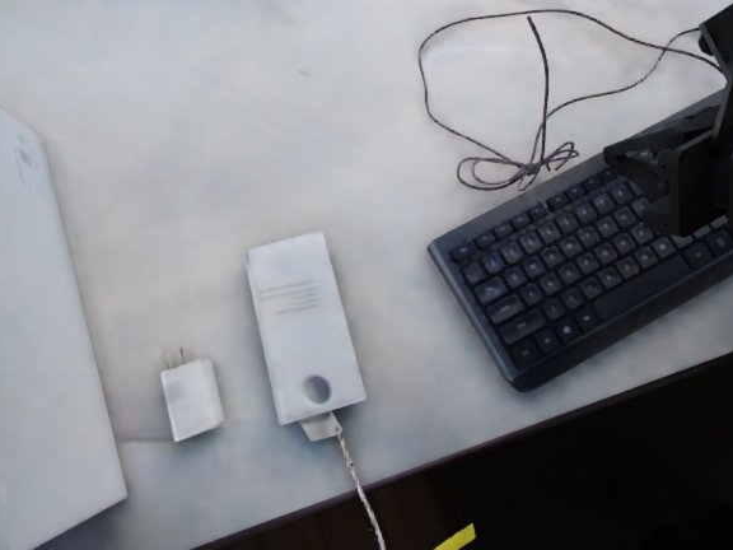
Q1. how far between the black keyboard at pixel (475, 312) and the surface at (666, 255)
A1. 6.9 inches

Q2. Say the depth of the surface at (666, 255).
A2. 15.2 inches

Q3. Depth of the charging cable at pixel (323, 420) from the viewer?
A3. 13.0 inches

